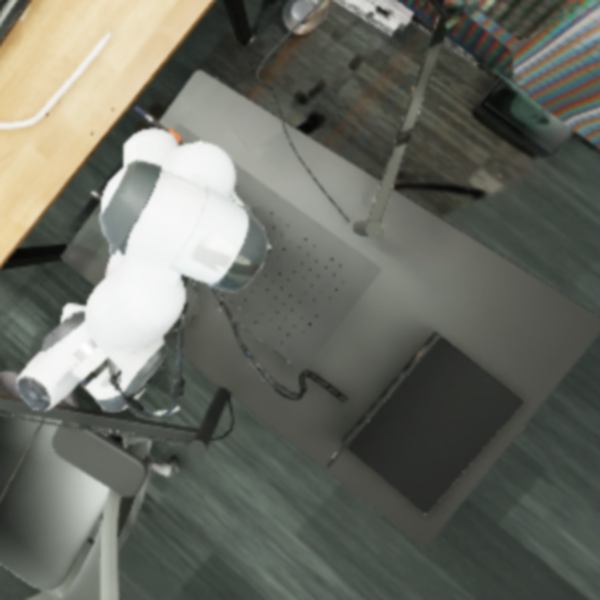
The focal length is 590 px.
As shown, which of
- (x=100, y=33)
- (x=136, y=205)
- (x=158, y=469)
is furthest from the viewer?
(x=158, y=469)

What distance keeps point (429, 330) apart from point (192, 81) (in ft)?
2.67

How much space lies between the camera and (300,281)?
4.649 feet

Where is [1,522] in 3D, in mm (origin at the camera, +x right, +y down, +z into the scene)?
(-848, 627, 1678)

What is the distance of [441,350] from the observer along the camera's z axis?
4.723 ft

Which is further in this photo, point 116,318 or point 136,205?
point 116,318

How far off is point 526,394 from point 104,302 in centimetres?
107.4

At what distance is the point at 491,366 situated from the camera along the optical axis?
146.4 centimetres

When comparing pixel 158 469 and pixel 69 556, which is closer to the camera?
pixel 69 556

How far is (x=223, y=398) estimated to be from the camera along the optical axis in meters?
1.39

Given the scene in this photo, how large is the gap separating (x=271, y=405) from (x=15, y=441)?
76.8 cm

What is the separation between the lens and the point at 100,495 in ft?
5.47

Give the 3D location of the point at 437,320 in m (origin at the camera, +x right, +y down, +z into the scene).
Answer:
(0.309, 0.039, 1.449)

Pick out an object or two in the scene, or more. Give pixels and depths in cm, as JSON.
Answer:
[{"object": "laptop", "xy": [401, 429], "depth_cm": 146.4}]

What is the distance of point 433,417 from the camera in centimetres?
146.0

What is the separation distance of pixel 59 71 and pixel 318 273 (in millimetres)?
822

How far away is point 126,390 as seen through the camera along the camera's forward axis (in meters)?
0.93

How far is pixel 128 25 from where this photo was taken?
4.422 feet
